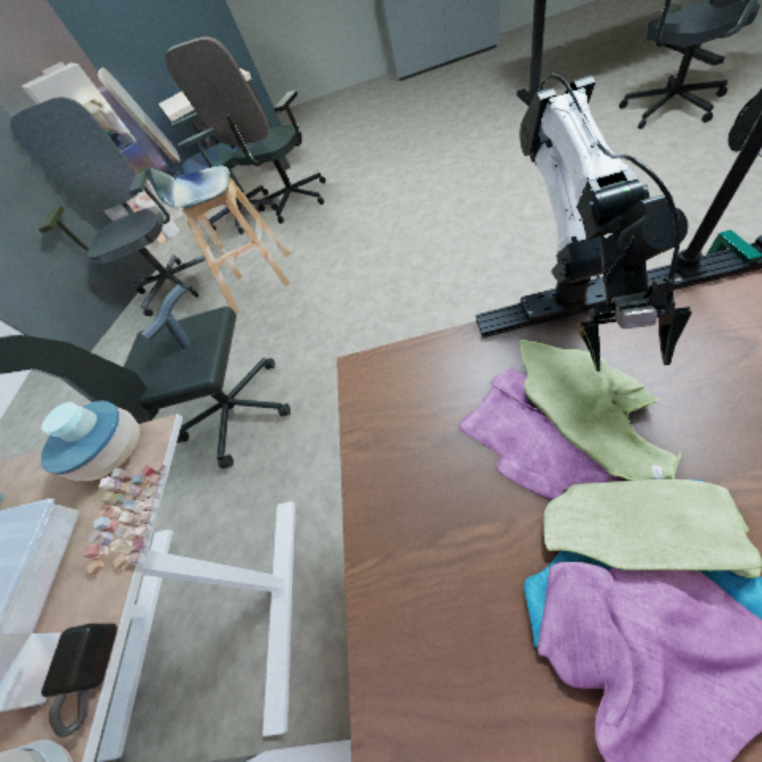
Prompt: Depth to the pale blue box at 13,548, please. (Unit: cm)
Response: 68.3 cm

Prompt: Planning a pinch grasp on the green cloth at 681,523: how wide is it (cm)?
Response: 13.5 cm

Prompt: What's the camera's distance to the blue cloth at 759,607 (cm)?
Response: 44.6 cm

